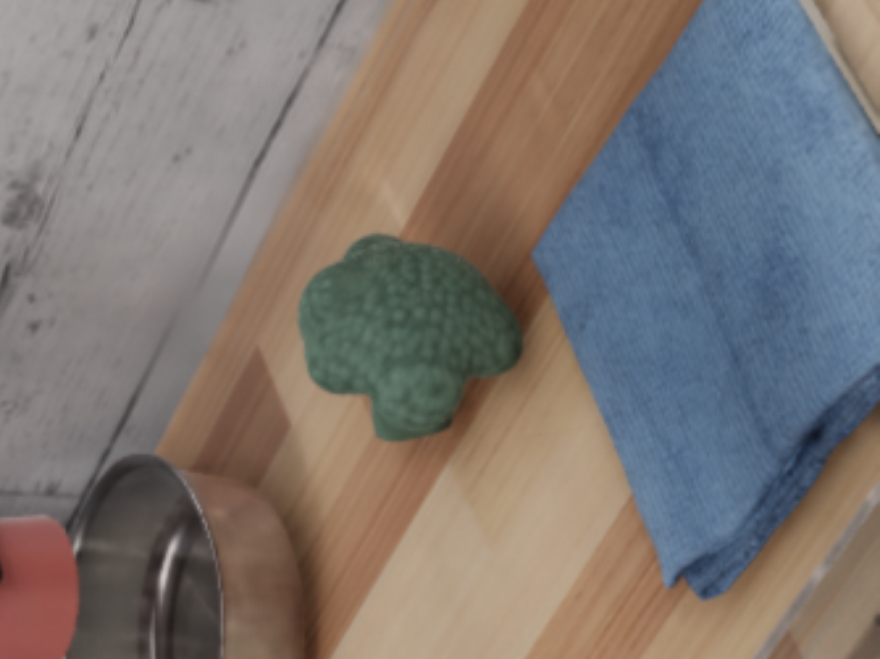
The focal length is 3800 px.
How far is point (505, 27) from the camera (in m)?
0.911
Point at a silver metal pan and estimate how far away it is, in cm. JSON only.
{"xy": [169, 542], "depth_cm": 104.8}
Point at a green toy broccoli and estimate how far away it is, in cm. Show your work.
Pixel: (416, 303)
Edges: (335, 393), (474, 265)
Size in the image = √((474 − 335)² + (393 − 265)²) = 189 px
Physical size ≈ 4.6 cm
Distance from the camera = focal length × physical size / size in the image = 3800 × 4.6 / 189 = 92.5 cm
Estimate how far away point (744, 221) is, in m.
0.804
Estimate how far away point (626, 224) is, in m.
0.845
